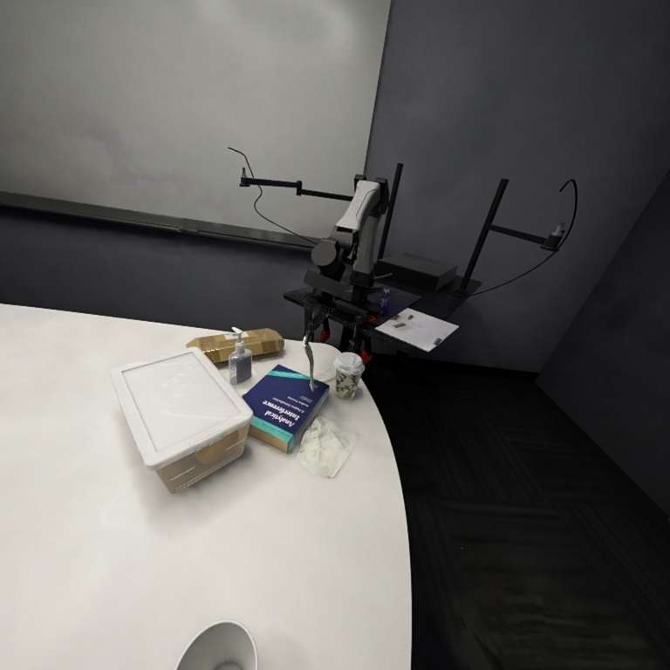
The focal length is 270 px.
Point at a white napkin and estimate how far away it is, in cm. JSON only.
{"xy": [318, 449], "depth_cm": 66.1}
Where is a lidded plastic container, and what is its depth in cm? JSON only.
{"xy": [212, 461], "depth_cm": 55.5}
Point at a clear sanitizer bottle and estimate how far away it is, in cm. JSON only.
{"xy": [244, 362], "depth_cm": 79.8}
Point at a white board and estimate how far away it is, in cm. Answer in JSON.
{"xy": [428, 330], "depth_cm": 100.7}
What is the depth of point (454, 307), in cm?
127.0
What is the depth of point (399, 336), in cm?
93.5
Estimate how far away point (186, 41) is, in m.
1.358
